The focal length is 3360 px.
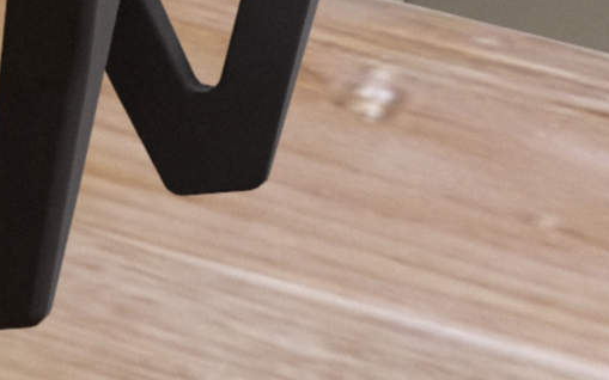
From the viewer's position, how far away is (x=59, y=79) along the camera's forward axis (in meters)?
0.38

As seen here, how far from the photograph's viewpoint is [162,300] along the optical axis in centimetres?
61.7

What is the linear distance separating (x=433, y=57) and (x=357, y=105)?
0.03m

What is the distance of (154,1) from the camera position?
1.589 feet

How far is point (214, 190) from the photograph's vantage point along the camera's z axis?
482mm

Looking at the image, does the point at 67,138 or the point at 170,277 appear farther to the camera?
the point at 170,277

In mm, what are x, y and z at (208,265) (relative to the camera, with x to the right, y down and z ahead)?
(-18, 14, 627)

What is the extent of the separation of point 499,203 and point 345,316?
50 mm

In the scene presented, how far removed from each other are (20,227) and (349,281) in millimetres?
242

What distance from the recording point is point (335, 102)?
26.73 inches

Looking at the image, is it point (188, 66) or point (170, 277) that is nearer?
point (188, 66)

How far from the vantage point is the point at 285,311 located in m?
0.62

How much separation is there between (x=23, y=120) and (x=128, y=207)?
0.26 metres

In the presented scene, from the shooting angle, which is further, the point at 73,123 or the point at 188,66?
the point at 188,66

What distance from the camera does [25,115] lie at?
0.38 meters

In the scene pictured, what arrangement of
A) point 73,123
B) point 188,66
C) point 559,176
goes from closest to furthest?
point 73,123 < point 188,66 < point 559,176

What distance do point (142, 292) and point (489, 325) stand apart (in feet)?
0.21

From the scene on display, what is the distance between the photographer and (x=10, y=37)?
37.8cm

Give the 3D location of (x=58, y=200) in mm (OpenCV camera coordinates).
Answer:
(-28, 1, 385)

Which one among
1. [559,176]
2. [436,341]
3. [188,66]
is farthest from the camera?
[559,176]

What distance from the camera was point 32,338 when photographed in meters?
0.60

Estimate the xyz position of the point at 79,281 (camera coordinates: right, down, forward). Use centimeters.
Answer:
(-4.1, 1.7, 62.1)
